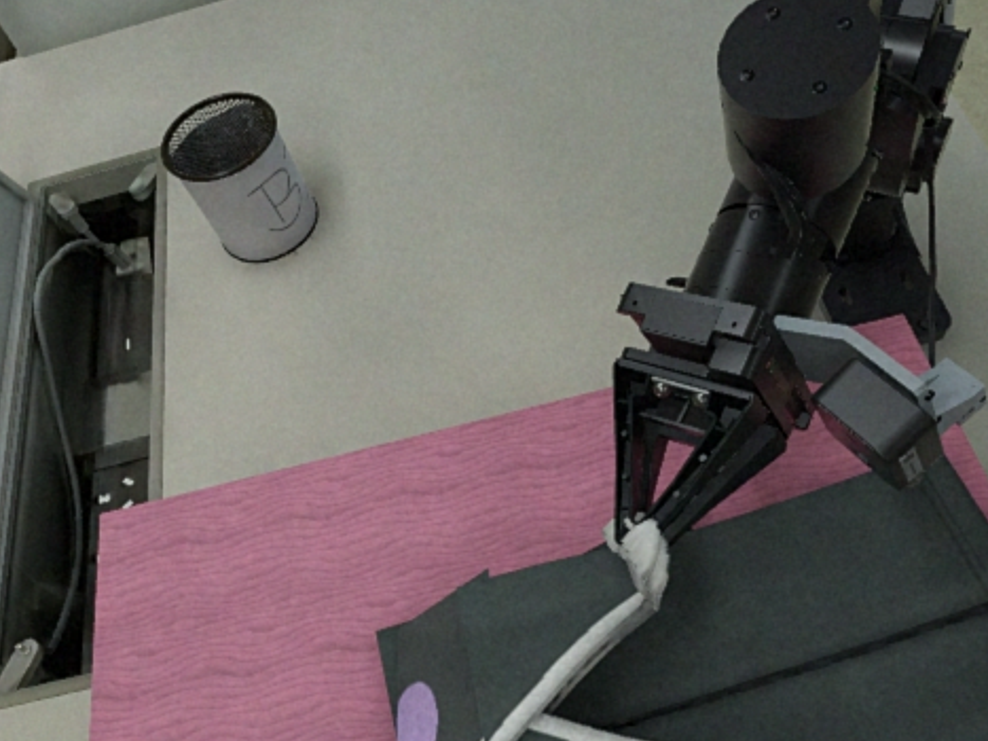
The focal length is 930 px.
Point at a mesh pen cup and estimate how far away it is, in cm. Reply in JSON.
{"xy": [276, 212], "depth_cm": 73.3}
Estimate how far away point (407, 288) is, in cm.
72.5
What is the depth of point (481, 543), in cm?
48.7
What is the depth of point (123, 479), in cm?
79.8
